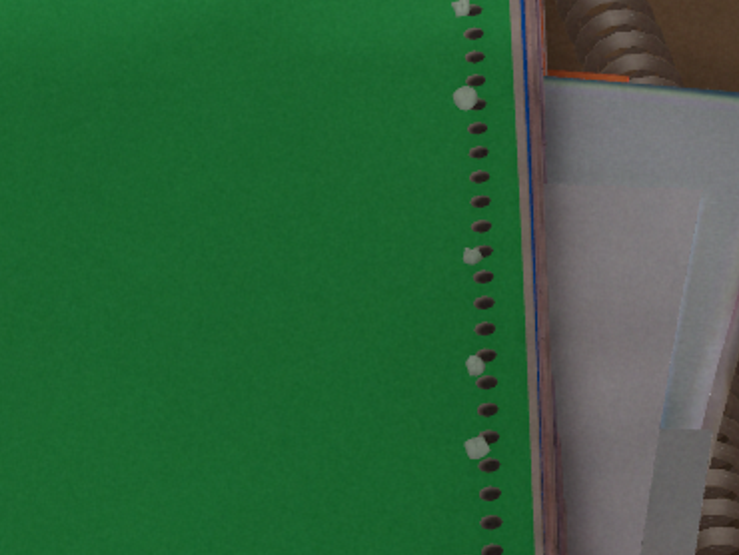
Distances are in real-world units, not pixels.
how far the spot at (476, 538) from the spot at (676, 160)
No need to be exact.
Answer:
Around 10 cm.
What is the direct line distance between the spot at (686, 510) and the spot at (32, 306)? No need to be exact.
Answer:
Around 11 cm.
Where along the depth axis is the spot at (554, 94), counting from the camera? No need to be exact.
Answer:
Around 72 cm.
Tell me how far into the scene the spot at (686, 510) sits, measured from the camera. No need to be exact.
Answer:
Around 65 cm.
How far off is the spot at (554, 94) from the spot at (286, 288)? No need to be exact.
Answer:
Around 7 cm.
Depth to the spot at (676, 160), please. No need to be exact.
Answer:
Around 70 cm.
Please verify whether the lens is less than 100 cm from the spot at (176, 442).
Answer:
Yes.
